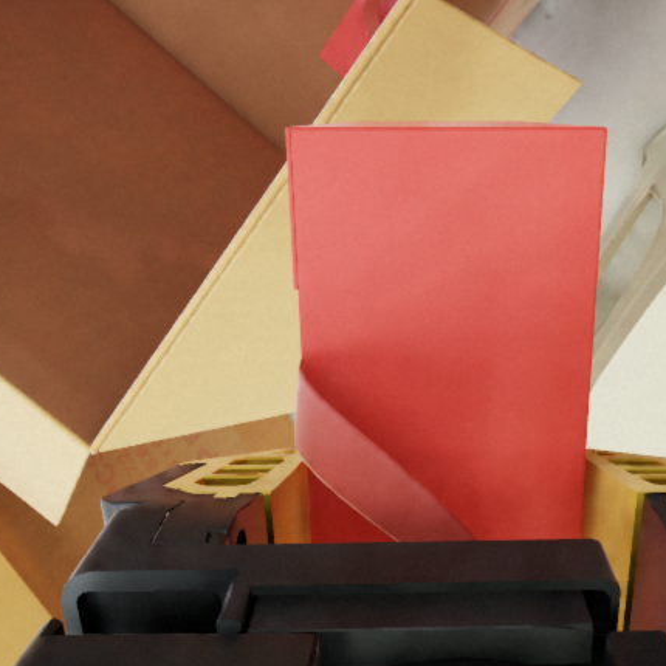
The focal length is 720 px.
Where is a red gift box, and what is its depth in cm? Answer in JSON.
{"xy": [432, 389], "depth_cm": 14.2}
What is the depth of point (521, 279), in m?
0.136
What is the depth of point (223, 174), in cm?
74.7
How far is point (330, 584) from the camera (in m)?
0.088
